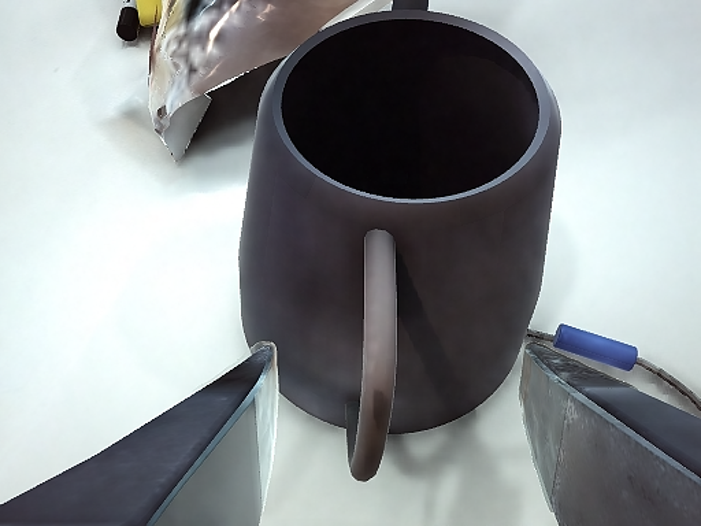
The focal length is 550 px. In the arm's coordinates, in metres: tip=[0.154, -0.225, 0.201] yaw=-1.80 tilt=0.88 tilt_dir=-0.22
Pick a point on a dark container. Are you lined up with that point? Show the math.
Dark container: at (358, 285)
Going straight down, the gripper lands at: (373, 507)
Gap right in the image ≈ -0.008 m
Gap up in the image ≈ 0.059 m
Image right, in the arm's axes = (cos(yaw), sin(yaw)) = (cos(-1.80), sin(-1.80)) = (-0.227, -0.974)
Image up, in the arm's axes = (-sin(yaw), cos(yaw)) = (0.974, -0.227)
Move = gap right × image right + gap up × image up = -0.008 × (-0.227, -0.974) + 0.059 × (0.974, -0.227) = (0.059, -0.006) m
New position = tip + move = (0.154, -0.225) + (0.059, -0.006) = (0.213, -0.231) m
Length of the move = √(0.059² + (-0.006)²) = 0.059 m
Lined up (within 0.02 m)? 0.059 ≥ 0.02, so no
